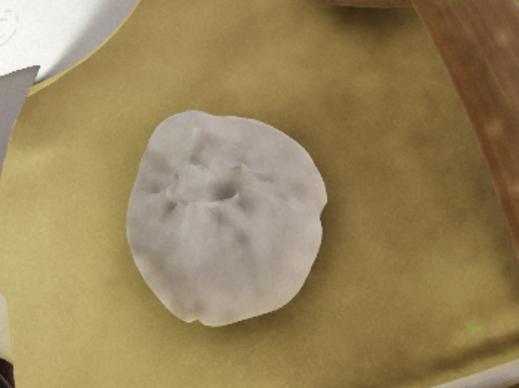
- What distance is the white dough bun from the camera at?
1) 12.3 cm
2) 6.8 cm
3) 22.5 cm
- 2
- Could you tell me the width of the white dough bun?
1) 3.7 cm
2) 1.8 cm
3) 0.9 cm
- 1
